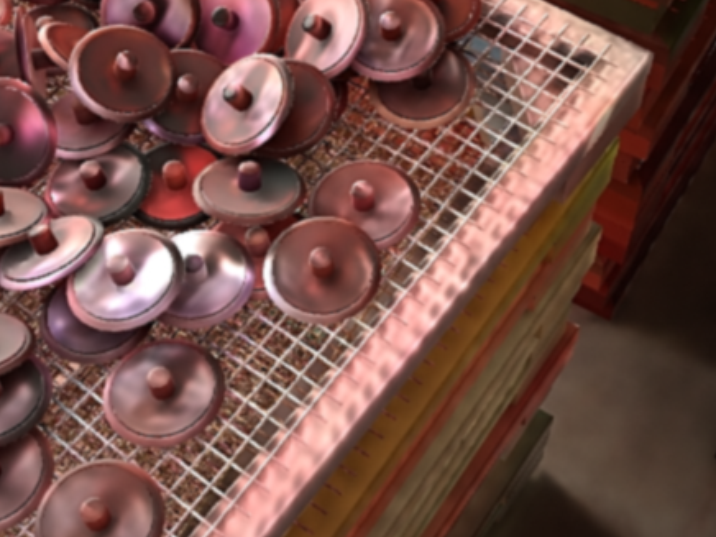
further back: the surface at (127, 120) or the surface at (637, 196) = The surface at (637, 196)
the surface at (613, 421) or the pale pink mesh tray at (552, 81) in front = The pale pink mesh tray at (552, 81)
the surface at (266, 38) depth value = 81.4 cm
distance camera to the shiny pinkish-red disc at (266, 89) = 77.4 cm
